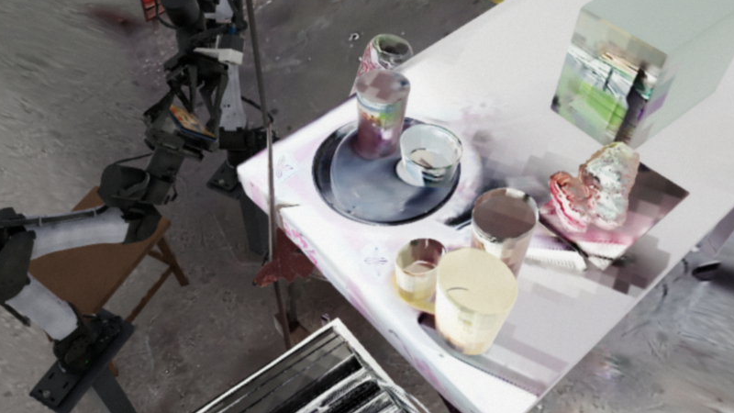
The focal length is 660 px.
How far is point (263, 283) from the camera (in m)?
1.363
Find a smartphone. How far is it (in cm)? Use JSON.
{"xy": [182, 119], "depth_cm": 118.7}
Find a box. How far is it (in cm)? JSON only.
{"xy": [678, 57], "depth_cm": 110.1}
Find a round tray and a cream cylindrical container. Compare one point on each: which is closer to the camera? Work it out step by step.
Round tray: at (363, 175), depth ≈ 125.2 cm
Cream cylindrical container: at (469, 279), depth ≈ 101.4 cm
Compare the depths: 101.4 < 125.2
Closer: cream cylindrical container
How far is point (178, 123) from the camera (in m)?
1.156
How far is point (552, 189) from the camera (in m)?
1.139
